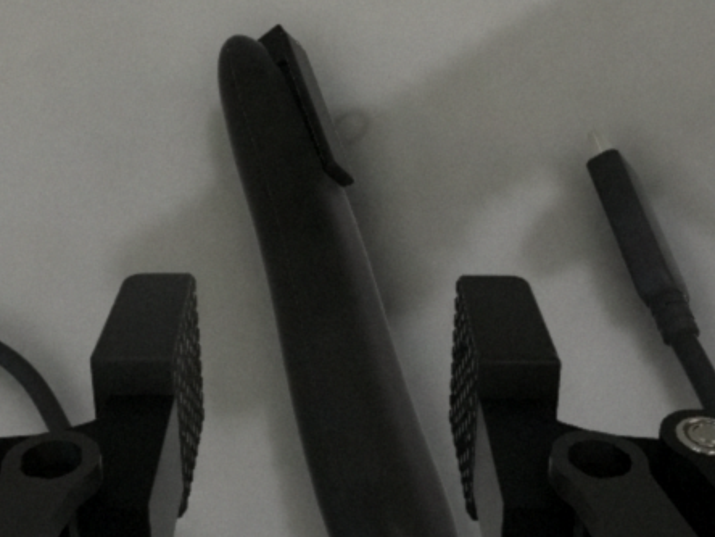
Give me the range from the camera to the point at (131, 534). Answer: Close to 86 millimeters.
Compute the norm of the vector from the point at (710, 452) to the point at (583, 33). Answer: Roughly 157 millimeters.
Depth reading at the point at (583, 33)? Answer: 228 millimeters from the camera.
